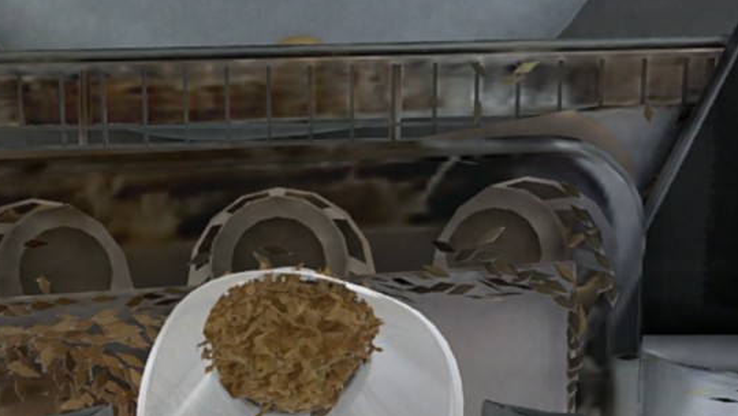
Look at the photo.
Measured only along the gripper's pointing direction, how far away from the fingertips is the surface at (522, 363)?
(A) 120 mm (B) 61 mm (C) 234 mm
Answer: (B)
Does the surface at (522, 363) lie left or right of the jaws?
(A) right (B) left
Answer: (A)
